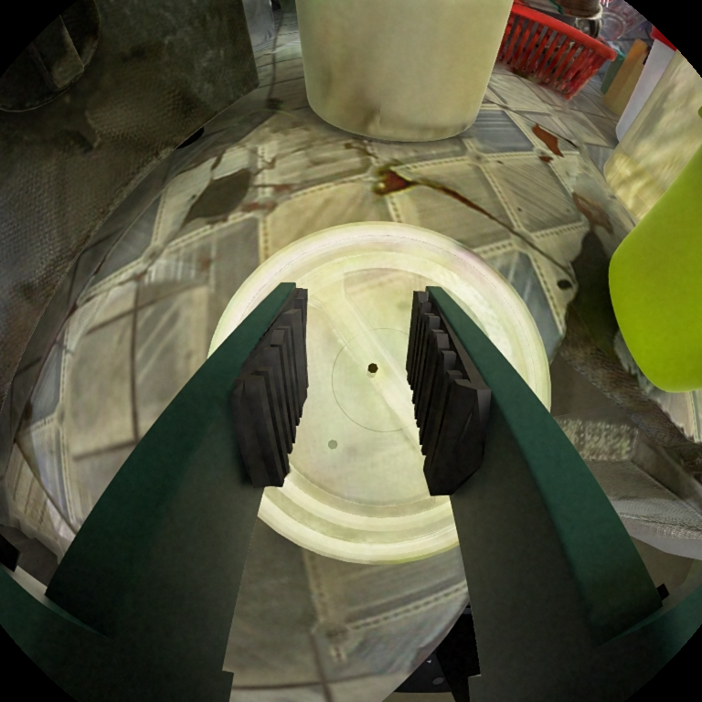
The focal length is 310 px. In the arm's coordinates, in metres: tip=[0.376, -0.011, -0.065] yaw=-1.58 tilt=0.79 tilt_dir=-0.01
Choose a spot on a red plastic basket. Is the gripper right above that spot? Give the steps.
Red plastic basket: at (568, 92)
Where the gripper would land: (358, 349)
Gap right in the picture ≈ 0.233 m
Gap up in the picture ≈ 0.314 m
Picture right, in the arm's axes = (cos(yaw), sin(yaw)) = (cos(-1.58), sin(-1.58)) = (-0.009, -1.000)
Picture up, in the arm's axes = (-sin(yaw), cos(yaw)) = (1.000, -0.009)
Move = gap right × picture right + gap up × picture up = 0.233 × (-0.009, -1.000) + 0.314 × (1.000, -0.009) = (0.312, -0.236) m
Target = tip + move = (0.376, -0.011) + (0.312, -0.236) = (0.688, -0.247) m
Distance to move = √(0.312² + (-0.236)²) = 0.391 m
Lined up (within 0.02 m)? 0.391 ≥ 0.02, so no
